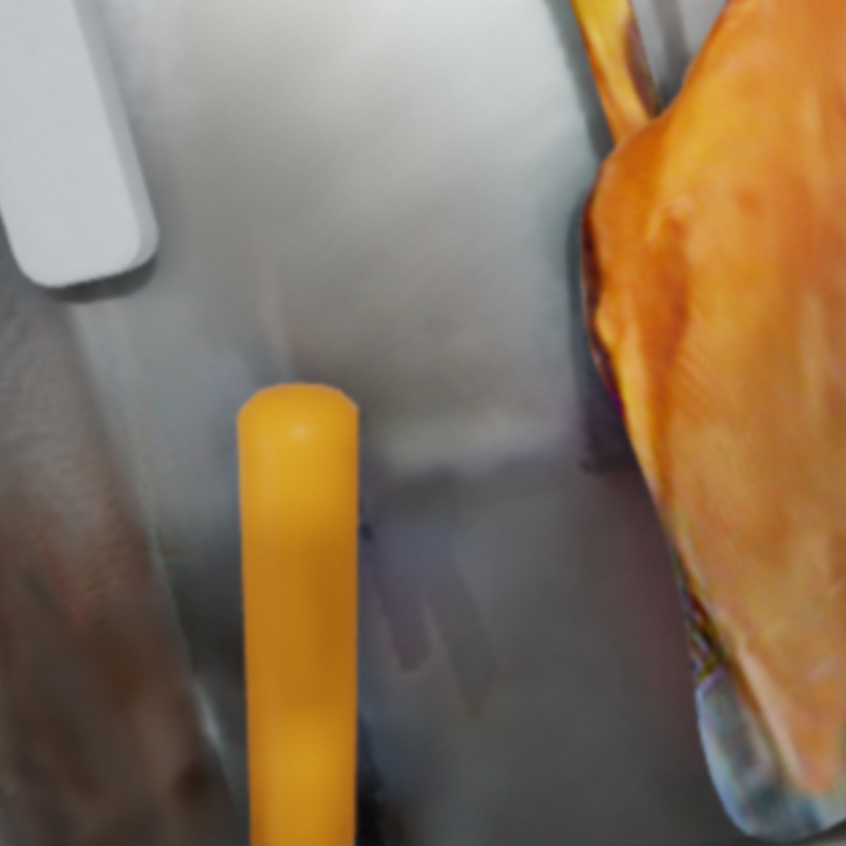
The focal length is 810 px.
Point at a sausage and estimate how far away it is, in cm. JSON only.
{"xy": [302, 433], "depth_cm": 12.7}
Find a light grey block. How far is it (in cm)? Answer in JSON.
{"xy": [12, 52], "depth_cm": 12.2}
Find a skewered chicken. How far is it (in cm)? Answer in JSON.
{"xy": [772, 380], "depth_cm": 12.4}
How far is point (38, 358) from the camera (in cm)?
13.6
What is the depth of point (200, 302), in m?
0.143
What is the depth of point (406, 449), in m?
0.150
